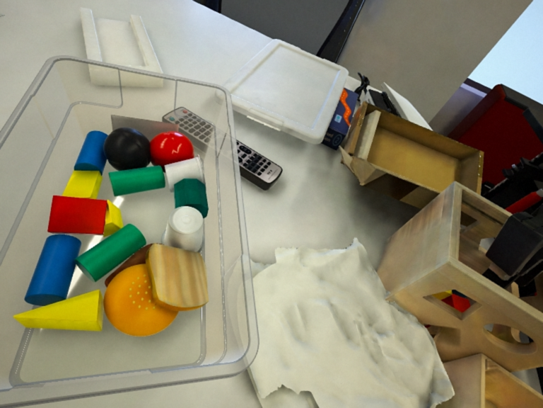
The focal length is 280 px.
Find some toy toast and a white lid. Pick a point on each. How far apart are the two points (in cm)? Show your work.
Toy toast: at (171, 282), depth ≈ 27.7 cm
White lid: at (301, 88), depth ≈ 57.7 cm
Gap across the image ≈ 35.2 cm
Depth gap = 57.7 - 27.7 = 30.0 cm
Distance = √(gap across the image² + depth gap²) = √(35.2² + 30.0²) = 46.2 cm
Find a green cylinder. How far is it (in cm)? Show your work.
Location: (129, 180)
Edge pixels: (135, 168), (139, 192)
Apparent size = √((139 - 135)² + (192 - 168)²) = 24 px
Physical size ≈ 3.0 cm
Distance from the camera = focal length · physical size / apparent size = 280 · 3.0 / 24 = 35.0 cm
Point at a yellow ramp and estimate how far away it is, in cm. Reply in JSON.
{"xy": [87, 315], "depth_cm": 23.9}
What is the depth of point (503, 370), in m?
0.294
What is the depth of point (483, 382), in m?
0.278
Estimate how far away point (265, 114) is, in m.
0.476
